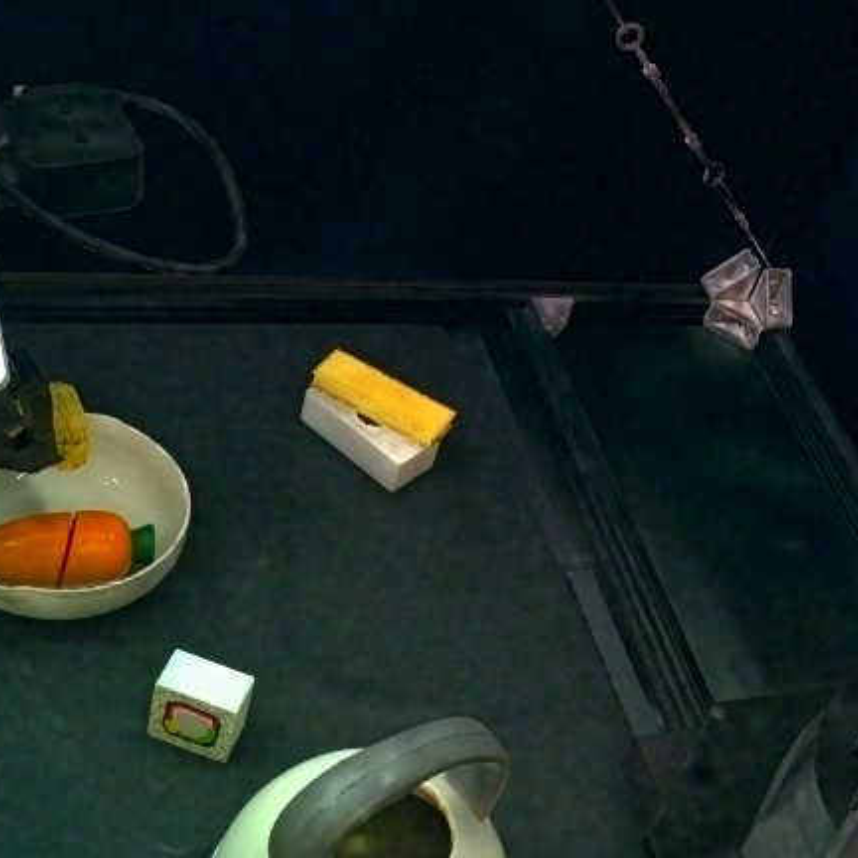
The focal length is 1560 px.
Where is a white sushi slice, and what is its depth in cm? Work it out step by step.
Pixel: (203, 696)
Edge pixels: (155, 689), (244, 721)
Size in the image = √((244 - 155)² + (721 - 689)²) = 95 px
True size ≈ 4.3 cm
Depth = focal length × true size / size in the image = 1560 × 4.3 / 95 = 70.6 cm
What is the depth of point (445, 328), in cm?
94.2
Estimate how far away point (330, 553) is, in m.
0.79
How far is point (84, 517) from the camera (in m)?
0.71
